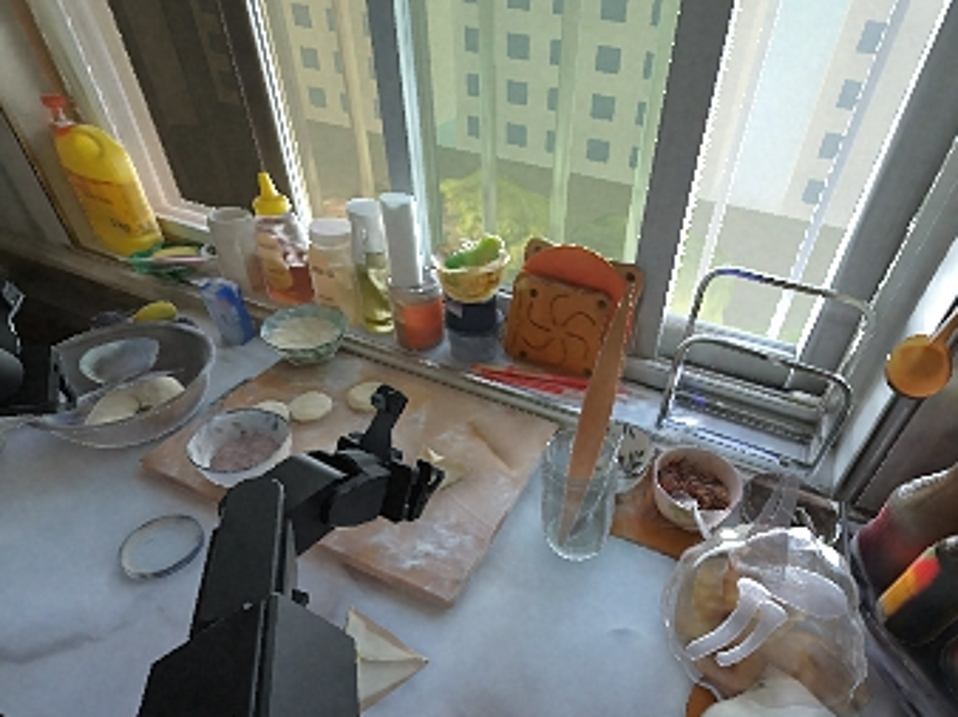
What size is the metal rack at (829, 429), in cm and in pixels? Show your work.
Actual size: about 21.0 cm
Edge pixels: (683, 337), (853, 395)
Apparent size = sqrt((853 - 683)^2 + (395 - 337)^2) = 180 px
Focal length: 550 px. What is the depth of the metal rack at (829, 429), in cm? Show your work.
Depth = focal length * actual size / apparent size = 550 * 21.0 / 180 = 64.2 cm
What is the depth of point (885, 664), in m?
0.57
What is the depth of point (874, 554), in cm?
62.4
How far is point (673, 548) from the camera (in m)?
0.68
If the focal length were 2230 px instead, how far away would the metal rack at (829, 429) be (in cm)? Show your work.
Depth = focal length * actual size / apparent size = 2230 * 21.0 / 180 = 260.2 cm
